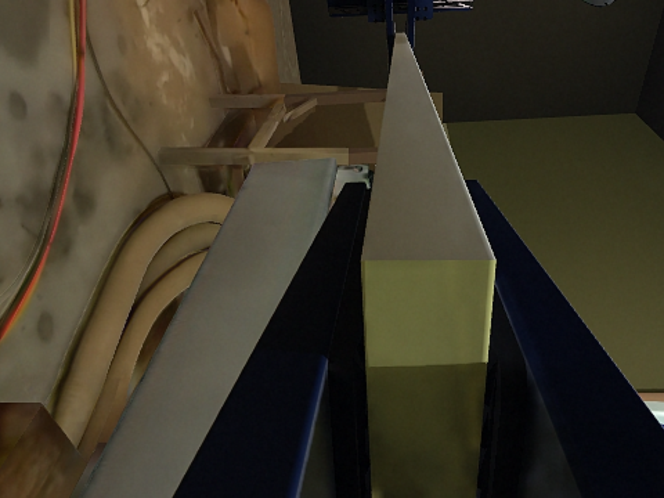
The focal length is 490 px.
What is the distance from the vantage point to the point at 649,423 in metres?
0.029

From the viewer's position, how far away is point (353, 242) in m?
0.061

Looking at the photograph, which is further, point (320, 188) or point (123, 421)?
point (320, 188)

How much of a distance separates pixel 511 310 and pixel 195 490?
0.094 ft

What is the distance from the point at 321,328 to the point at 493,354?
0.014 meters

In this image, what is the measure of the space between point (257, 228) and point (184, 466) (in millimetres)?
164

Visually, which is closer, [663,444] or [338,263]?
[663,444]

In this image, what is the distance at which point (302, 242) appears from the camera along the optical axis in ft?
0.987

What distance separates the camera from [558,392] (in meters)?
0.032

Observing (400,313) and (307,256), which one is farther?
(307,256)

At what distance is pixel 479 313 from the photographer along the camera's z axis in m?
0.034

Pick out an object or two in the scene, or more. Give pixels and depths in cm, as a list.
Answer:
- white panel (422, 205): 4.3 cm

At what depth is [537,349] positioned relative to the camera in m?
0.037

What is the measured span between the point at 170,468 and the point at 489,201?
16.8 centimetres

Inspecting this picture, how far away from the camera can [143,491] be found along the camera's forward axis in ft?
0.593

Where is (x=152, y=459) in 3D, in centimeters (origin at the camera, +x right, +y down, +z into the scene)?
(-6.8, 8.0, 19.1)

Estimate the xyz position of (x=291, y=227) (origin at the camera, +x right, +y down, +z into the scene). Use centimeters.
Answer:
(-2.6, -1.4, 31.7)

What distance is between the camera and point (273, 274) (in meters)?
0.278
